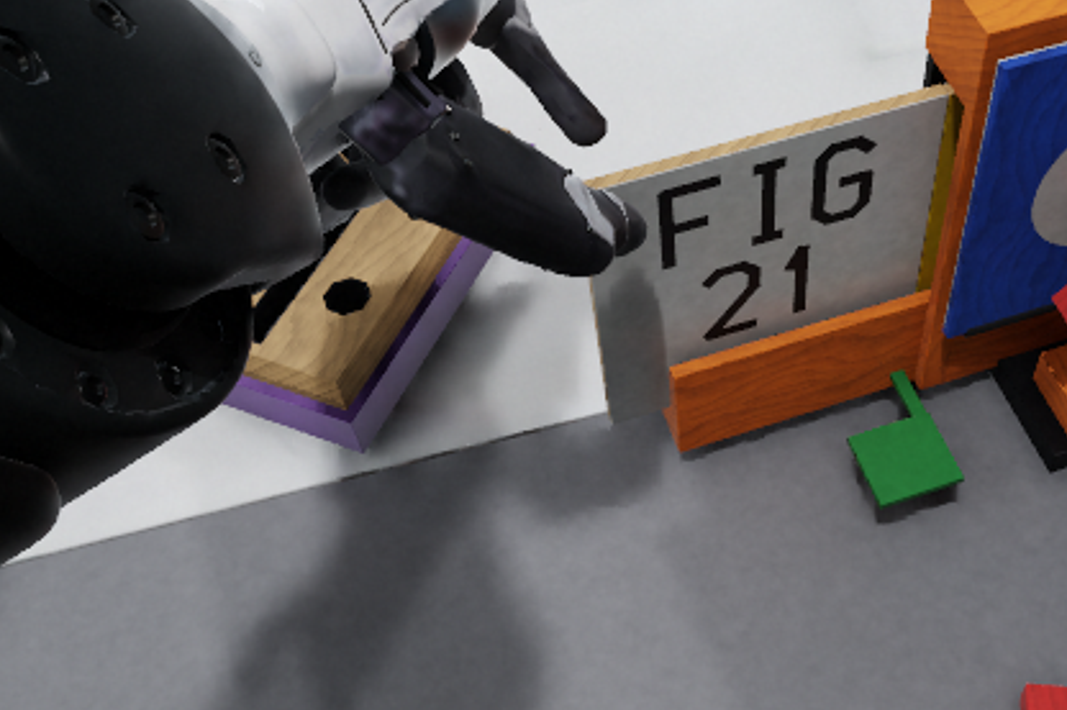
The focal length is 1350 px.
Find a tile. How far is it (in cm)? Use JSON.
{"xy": [845, 196], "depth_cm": 39.8}
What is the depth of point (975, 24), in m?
0.35
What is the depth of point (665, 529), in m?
0.46
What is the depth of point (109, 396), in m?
0.15
